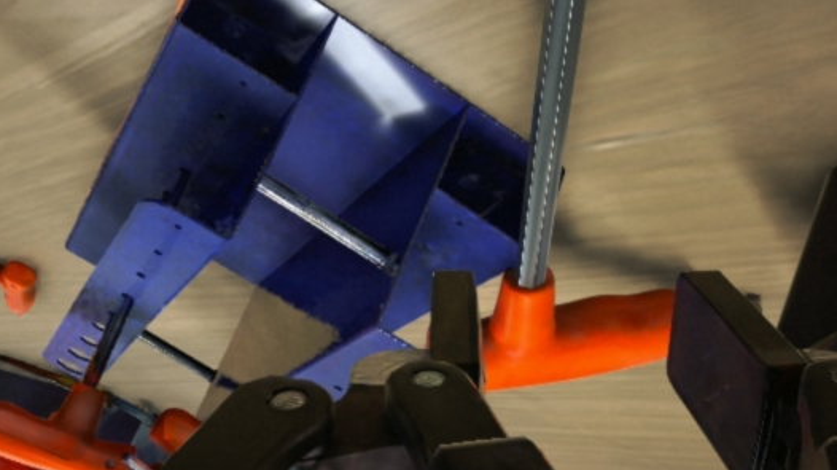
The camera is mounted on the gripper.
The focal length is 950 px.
Question: Lining up with the hex key at pixel (7, 435) — what's the left/right and up/down move for the gripper (inches)? Return JSON. Positive means left and down.
Answer: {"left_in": 5.6, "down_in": 2.9}

Question: Lateral shift needed to align the end effector with the small orange hex key at pixel (19, 297) (inches)? Return JSON. Count left as positive.
Answer: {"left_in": 9.7}

Question: Point (296, 228) is on the left or the right of the end effector? Return JSON.
Answer: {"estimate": "left"}

